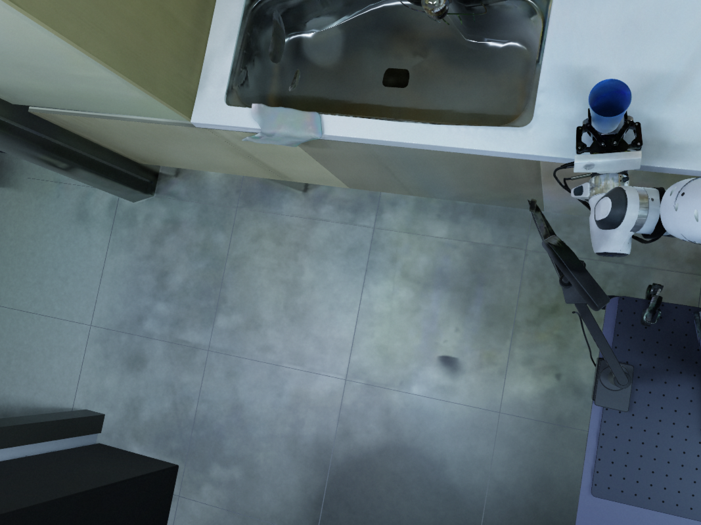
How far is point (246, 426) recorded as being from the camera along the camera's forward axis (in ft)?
8.63

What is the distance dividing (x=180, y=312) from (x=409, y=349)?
99.3cm

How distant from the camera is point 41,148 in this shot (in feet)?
7.49

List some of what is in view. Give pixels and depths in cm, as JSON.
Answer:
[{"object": "blue cup", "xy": [609, 95], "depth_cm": 148.0}, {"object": "grey cloth", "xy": [274, 122], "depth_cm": 180.0}]

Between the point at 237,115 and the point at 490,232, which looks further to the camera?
the point at 490,232

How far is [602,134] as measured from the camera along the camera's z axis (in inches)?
57.97

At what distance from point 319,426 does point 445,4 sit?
164.4cm

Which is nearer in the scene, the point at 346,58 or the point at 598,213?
the point at 598,213

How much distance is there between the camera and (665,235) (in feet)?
4.43

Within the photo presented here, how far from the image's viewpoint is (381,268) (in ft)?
8.38

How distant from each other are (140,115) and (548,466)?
176.7 cm

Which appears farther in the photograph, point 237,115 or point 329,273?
point 329,273

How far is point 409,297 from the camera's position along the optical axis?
250.4cm

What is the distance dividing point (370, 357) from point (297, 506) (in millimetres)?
637

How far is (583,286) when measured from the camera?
4.194ft

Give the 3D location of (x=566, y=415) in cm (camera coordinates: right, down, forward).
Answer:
(75.1, 53.1, 227.9)

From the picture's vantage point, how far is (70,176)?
254.3 centimetres

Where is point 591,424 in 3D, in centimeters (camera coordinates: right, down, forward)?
(58.1, 39.2, 158.0)
